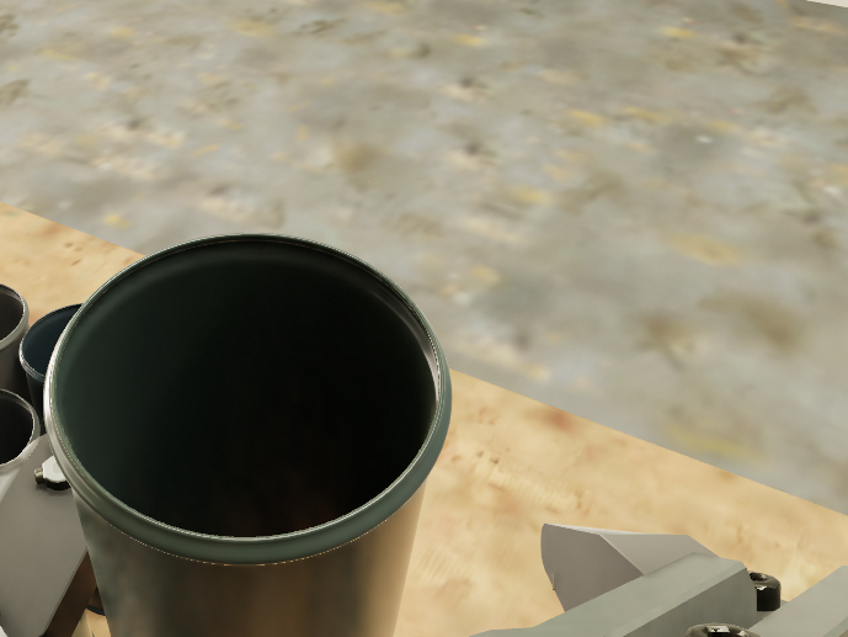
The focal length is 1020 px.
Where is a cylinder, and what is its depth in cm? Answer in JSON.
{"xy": [234, 419], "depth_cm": 30.6}
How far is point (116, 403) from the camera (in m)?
0.267
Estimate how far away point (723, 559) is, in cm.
10.0
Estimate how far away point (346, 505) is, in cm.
32.1
